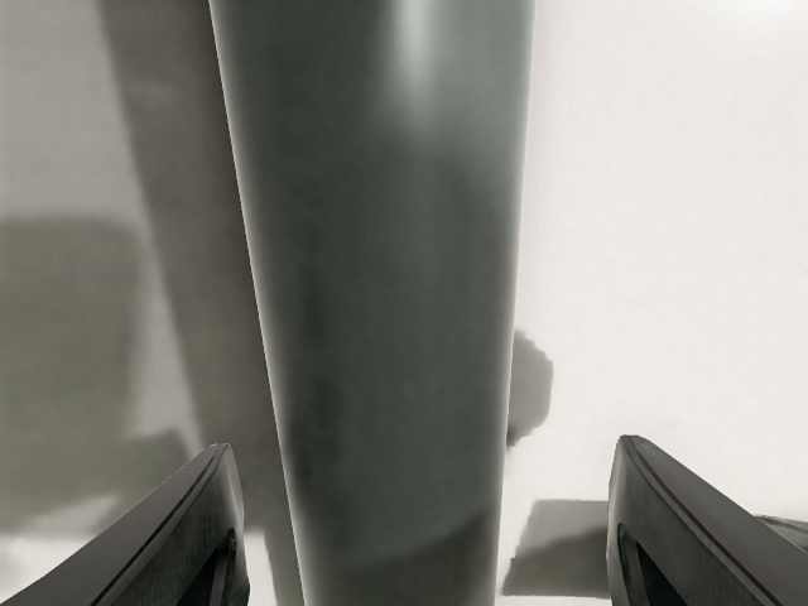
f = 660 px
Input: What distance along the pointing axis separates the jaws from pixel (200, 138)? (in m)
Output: 0.020 metres
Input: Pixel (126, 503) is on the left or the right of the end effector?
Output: left
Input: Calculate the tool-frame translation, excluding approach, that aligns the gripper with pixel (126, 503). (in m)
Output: left 0.056 metres, then down 0.027 metres
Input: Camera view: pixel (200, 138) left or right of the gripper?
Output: left
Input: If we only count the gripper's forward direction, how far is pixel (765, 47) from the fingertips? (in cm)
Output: 2.1 centimetres
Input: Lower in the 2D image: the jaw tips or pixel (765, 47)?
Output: the jaw tips
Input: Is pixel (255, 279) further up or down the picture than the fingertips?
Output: up
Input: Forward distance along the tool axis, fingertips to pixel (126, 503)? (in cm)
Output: 2.0 centimetres
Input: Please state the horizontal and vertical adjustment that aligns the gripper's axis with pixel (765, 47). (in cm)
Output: right 4.6 centimetres, then up 5.7 centimetres
